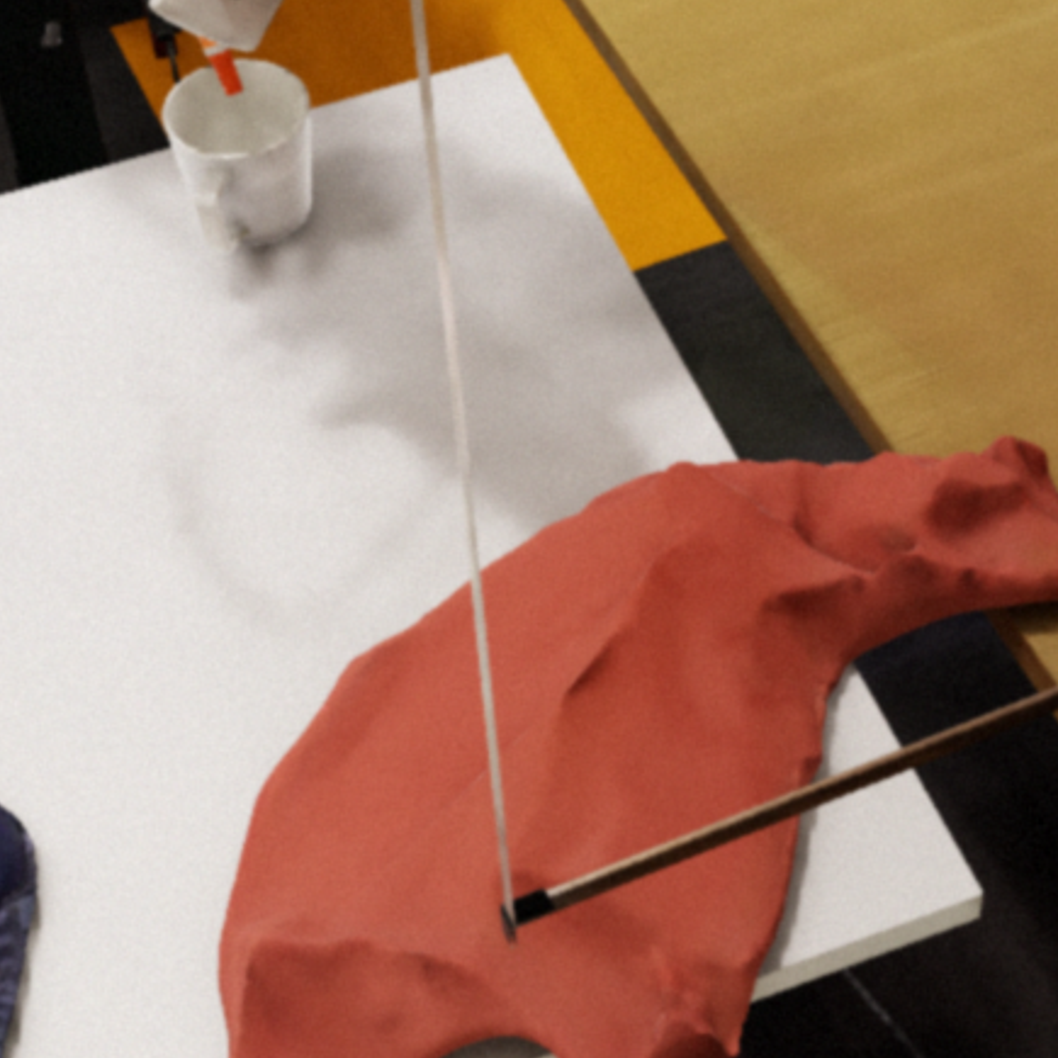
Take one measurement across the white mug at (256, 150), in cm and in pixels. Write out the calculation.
Actual size ~ 8.4 cm
Edge pixels: (180, 165), (308, 141)
Size in pixels = sqrt((308 - 180)**2 + (165 - 141)**2) = 130 px
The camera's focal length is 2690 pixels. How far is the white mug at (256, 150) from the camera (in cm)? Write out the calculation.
Distance from the camera = focal length * actual size / size in pixels = 2690 * 8.4 / 130 = 173.8 cm
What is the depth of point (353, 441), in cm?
168.1
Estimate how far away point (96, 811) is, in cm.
150.8
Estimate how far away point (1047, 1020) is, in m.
2.231
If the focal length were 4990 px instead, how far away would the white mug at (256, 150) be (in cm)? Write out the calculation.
Distance from the camera = focal length * actual size / size in pixels = 4990 * 8.4 / 130 = 322.4 cm
